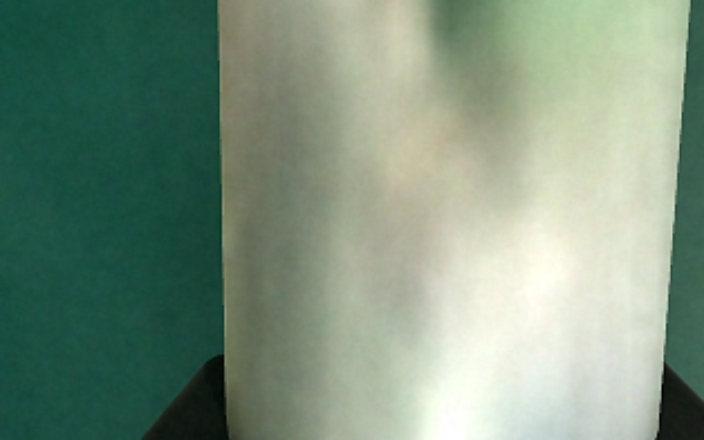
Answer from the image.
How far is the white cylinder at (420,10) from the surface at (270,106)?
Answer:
10 mm.
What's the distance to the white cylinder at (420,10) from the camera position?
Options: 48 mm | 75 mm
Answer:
75 mm
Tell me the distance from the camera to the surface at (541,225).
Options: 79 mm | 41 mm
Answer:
79 mm
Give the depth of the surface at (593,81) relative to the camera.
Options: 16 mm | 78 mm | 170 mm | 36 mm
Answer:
78 mm
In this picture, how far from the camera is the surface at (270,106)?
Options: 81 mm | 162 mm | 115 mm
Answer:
81 mm
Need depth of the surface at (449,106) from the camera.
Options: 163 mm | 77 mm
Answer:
77 mm
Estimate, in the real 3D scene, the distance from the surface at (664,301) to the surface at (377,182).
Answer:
21 mm.
